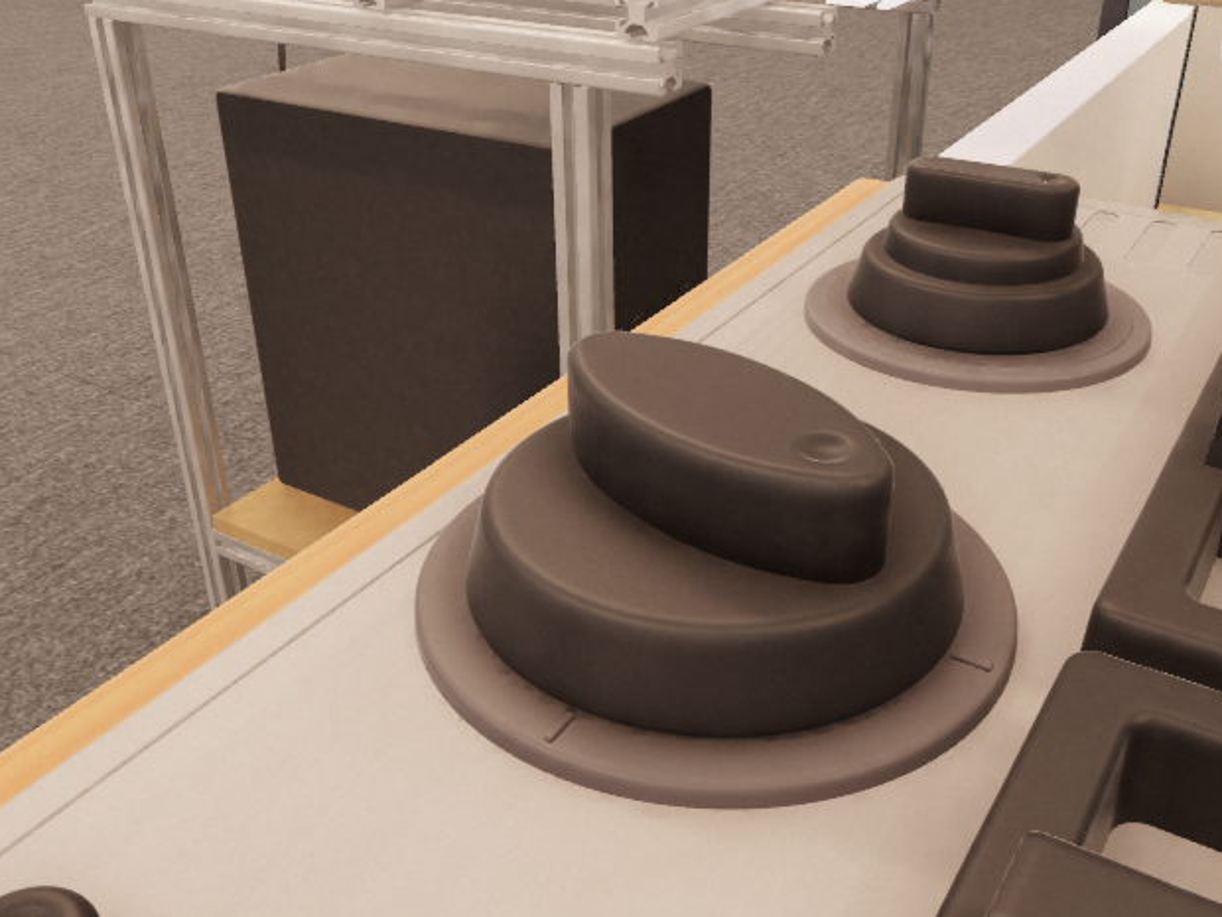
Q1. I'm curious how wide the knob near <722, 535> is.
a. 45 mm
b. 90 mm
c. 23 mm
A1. a

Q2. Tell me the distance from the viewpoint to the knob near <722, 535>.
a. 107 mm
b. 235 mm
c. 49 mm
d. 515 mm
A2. a

